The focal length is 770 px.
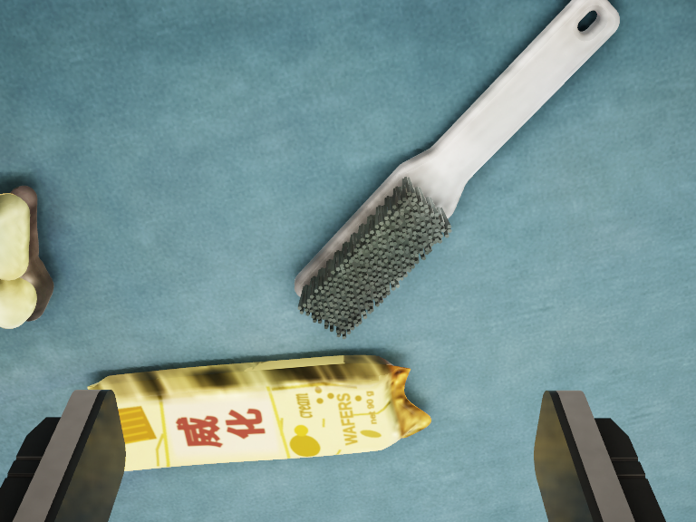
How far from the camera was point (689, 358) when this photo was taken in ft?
1.479

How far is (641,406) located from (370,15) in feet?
0.936

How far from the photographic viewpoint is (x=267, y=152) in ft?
1.264

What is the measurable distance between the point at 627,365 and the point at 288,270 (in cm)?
20.7

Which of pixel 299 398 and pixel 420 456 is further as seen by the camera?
pixel 420 456

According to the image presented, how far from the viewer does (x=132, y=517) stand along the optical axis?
0.508 meters

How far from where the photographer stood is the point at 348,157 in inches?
15.24

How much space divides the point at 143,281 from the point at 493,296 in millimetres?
192

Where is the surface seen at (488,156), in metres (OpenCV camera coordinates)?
(0.069, -0.051, 0.377)

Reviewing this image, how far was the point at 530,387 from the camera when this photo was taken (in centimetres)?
46.0

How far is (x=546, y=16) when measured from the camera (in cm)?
35.5

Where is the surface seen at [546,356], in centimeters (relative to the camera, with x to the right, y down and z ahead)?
(11.5, 5.6, 44.9)

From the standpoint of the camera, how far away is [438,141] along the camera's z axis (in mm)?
379

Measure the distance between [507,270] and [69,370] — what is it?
0.844ft

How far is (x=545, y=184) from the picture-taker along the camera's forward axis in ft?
1.298

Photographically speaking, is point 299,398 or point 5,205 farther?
point 299,398

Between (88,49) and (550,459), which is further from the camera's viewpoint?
(88,49)
